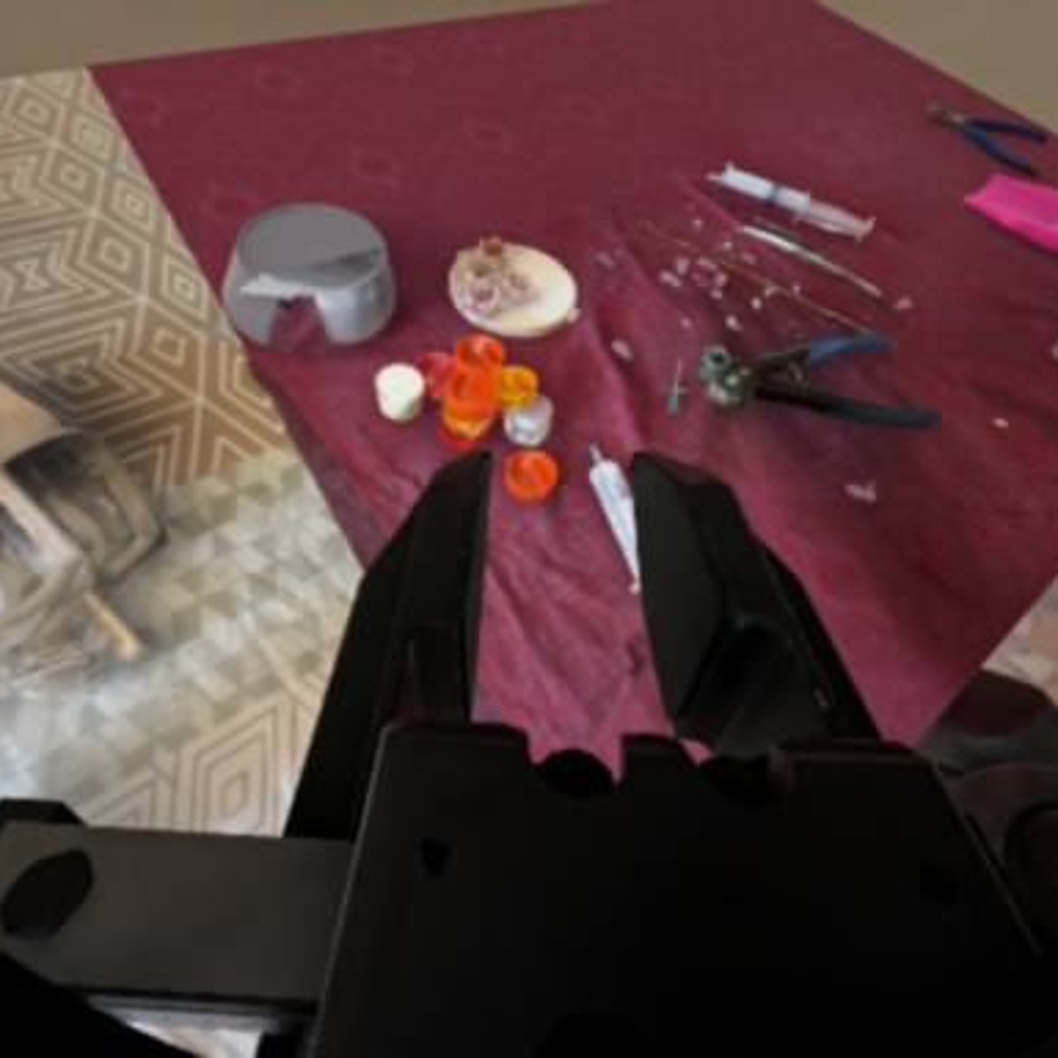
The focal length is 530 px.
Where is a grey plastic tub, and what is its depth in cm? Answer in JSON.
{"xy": [276, 268], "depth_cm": 32.2}
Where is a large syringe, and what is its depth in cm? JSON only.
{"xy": [728, 183], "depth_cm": 48.8}
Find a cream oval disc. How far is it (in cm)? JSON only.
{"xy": [516, 320], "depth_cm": 38.3}
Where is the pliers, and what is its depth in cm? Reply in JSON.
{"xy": [728, 389], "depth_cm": 35.4}
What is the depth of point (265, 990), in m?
0.031
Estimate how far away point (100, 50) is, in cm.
86.4
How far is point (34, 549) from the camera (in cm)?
24.6
